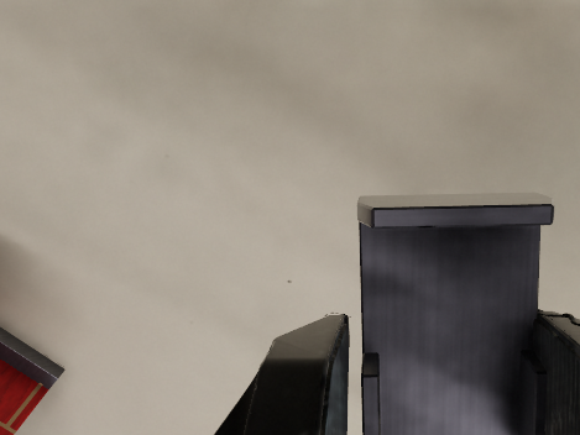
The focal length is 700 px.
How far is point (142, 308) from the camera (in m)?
0.26
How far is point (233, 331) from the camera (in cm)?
26.2
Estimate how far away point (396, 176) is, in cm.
21.0
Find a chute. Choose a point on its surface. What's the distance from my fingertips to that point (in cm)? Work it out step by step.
Where the fingertips would meet: at (448, 302), depth ~ 10.4 cm
Chute: at (484, 278), depth ~ 10.1 cm
Forward = object depth - fingertip depth = 10.1 - 10.4 = -0.3 cm
Right of the fingertips ~ 0.5 cm
Down from the fingertips ~ -0.4 cm
Straight-line distance = sqrt(forward**2 + right**2 + down**2) = sqrt((-0.3)**2 + 0.5**2 + (-0.4)**2) = 0.7 cm
